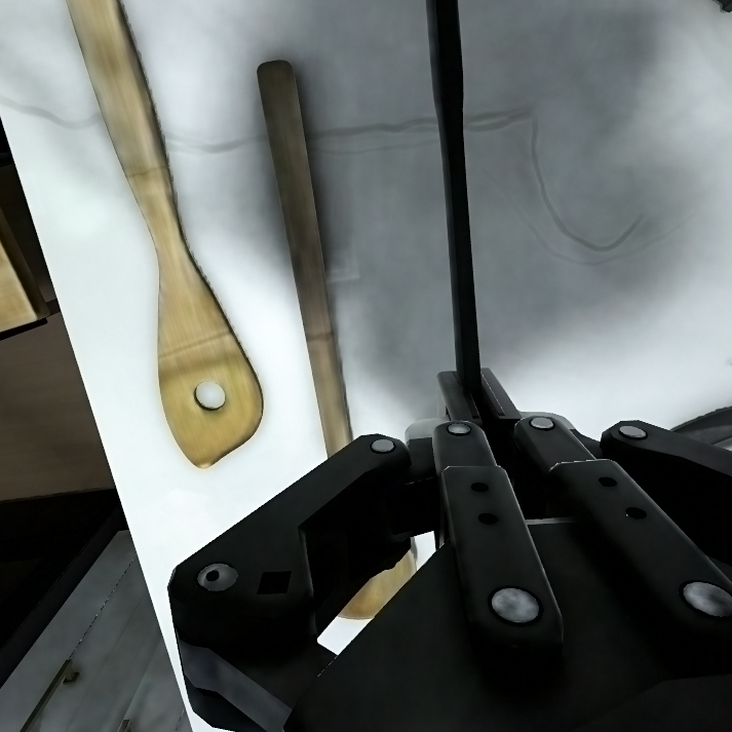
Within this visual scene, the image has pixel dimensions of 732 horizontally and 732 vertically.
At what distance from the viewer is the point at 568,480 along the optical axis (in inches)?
3.87

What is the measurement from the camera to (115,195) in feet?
1.00

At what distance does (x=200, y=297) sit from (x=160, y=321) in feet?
0.09

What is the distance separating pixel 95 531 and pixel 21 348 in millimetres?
464

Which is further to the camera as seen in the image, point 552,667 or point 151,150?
point 151,150

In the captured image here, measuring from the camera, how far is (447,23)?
155mm

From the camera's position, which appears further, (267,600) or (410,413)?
(410,413)

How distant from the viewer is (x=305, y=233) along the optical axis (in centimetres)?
29.2

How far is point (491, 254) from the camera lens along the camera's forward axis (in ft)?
1.03

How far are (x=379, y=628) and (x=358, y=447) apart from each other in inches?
1.88

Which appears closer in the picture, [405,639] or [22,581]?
[405,639]

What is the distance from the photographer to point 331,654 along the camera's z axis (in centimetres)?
8.0

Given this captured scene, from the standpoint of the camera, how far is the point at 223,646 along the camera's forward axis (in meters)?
0.08

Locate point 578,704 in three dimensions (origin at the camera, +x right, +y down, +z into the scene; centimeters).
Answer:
(2.5, 3.9, 6.4)

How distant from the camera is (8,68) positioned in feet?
0.94

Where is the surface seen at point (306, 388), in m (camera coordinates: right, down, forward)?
(-0.037, 0.014, 0.337)

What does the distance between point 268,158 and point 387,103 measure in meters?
0.07
